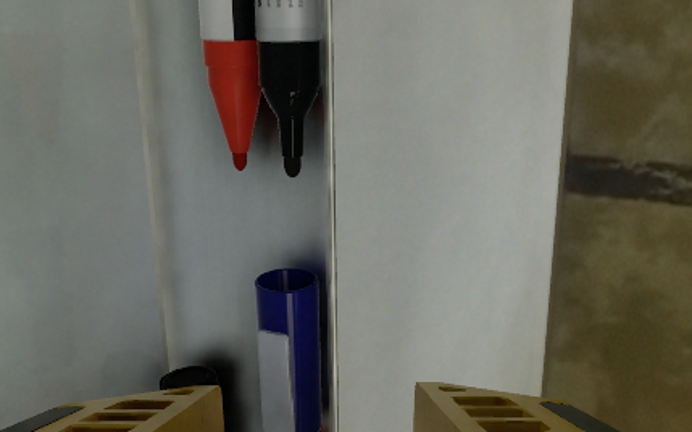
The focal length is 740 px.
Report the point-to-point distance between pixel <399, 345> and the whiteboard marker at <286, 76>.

About 12.2 inches.

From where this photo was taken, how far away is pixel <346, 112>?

13.5 inches from the camera.

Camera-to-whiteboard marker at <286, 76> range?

Approximately 6.6 inches.

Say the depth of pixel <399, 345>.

Close to 17.8 inches.

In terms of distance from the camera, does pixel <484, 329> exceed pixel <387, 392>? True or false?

True

